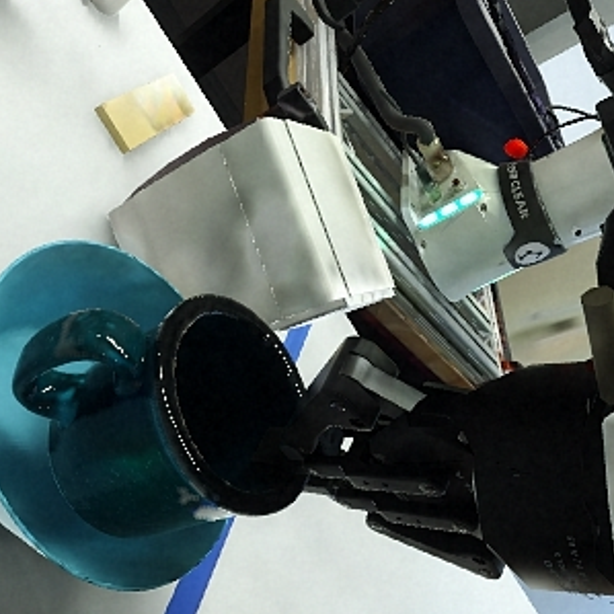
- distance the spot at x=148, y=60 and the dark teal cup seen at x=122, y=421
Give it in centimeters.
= 40.8
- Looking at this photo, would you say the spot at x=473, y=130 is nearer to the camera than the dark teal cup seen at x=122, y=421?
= no
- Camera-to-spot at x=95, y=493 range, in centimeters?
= 27.6
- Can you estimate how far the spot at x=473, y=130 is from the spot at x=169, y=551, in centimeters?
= 79.1
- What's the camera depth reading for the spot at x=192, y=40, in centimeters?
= 166.6
